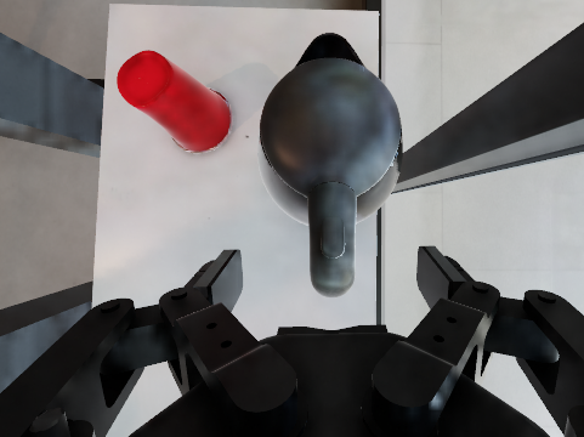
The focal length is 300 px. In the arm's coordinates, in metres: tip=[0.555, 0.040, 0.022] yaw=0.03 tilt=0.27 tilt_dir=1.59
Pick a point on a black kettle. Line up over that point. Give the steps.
Black kettle: pixel (341, 137)
Where the gripper would land: (329, 244)
Gap right in the image ≈ 0.010 m
Gap up in the image ≈ 0.079 m
Image right, in the arm's axes = (cos(yaw), sin(yaw)) = (cos(0.03), sin(0.03)) = (1.000, 0.030)
Image up, in the arm's axes = (-sin(yaw), cos(yaw)) = (-0.030, 1.000)
Move = gap right × image right + gap up × image up = 0.010 × (1.000, 0.030) + 0.079 × (-0.030, 1.000) = (0.008, 0.079) m
Goal = tip + move = (0.555, 0.040) + (0.008, 0.079) = (0.563, 0.119) m
Distance to move = √(0.008² + 0.079²) = 0.079 m
Lined up before the move (within 0.02 m)? 0.079 ≥ 0.02, so no
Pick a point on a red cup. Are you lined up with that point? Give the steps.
Red cup: pixel (187, 105)
Where the gripper would land: (329, 244)
Gap right in the image ≈ -0.161 m
Gap up in the image ≈ 0.149 m
Image right, in the arm's axes = (cos(yaw), sin(yaw)) = (cos(0.03), sin(0.03)) = (1.000, 0.030)
Image up, in the arm's axes = (-sin(yaw), cos(yaw)) = (-0.030, 1.000)
Move = gap right × image right + gap up × image up = -0.161 × (1.000, 0.030) + 0.149 × (-0.030, 1.000) = (-0.165, 0.144) m
Goal = tip + move = (0.555, 0.040) + (-0.165, 0.144) = (0.390, 0.184) m
Distance to move = √((-0.165)² + 0.144²) = 0.219 m
Lined up (within 0.02 m)? 0.219 ≥ 0.02, so no
